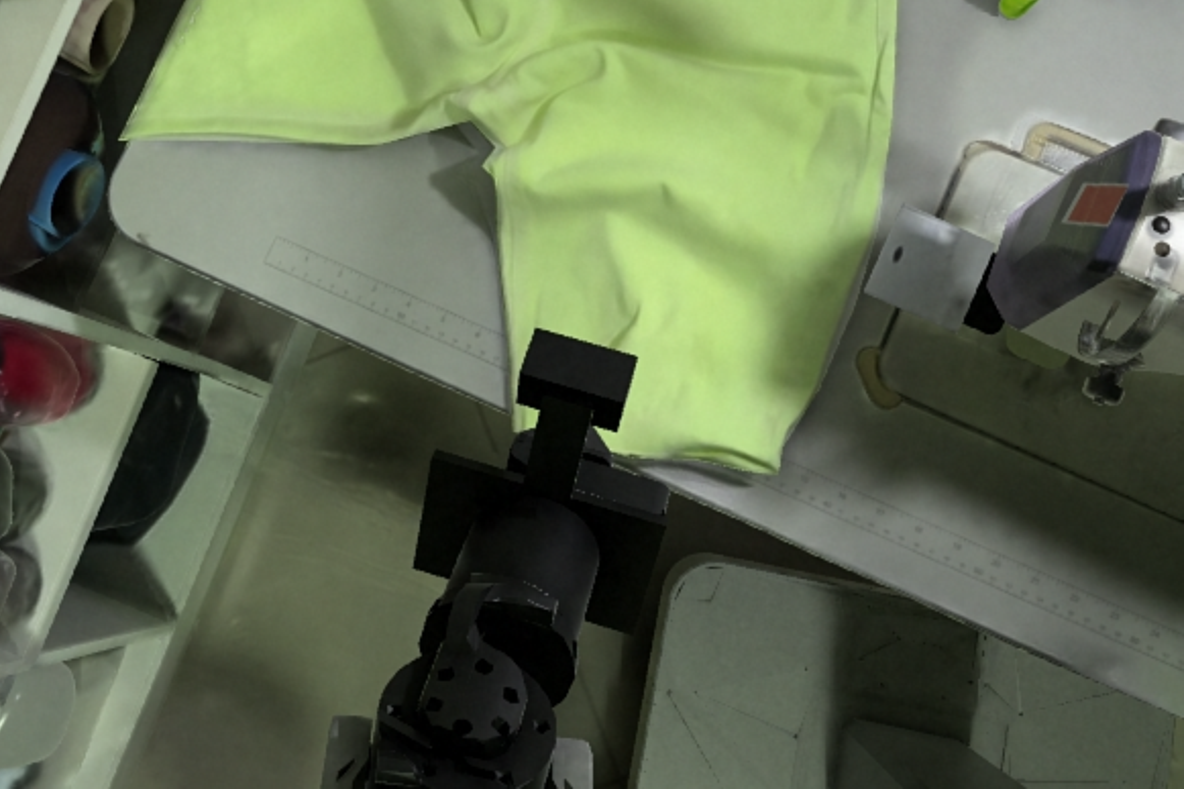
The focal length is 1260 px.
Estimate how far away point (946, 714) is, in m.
1.24
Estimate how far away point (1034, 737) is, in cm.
122.9
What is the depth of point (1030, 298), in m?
0.68
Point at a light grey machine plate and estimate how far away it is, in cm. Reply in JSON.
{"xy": [934, 274], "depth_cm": 81.3}
